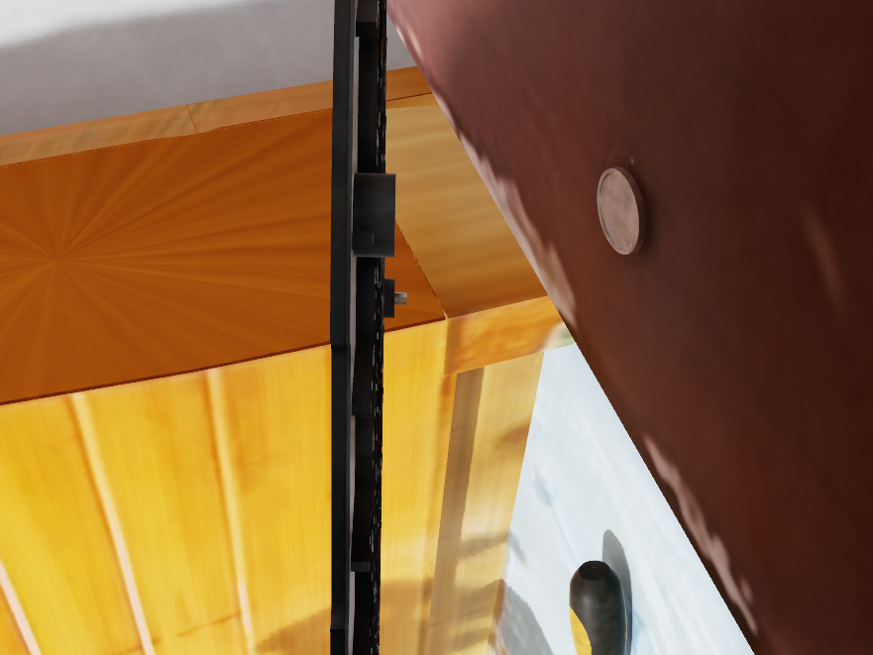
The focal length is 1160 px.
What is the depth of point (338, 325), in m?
0.116
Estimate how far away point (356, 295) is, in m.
0.131
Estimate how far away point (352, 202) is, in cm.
11.6
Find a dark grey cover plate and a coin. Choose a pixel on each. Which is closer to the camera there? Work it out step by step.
Dark grey cover plate: pixel (354, 70), depth: about 11.5 cm
Coin: pixel (616, 205), depth: about 27.1 cm
Comparison: 11.5 < 27.1
Answer: dark grey cover plate
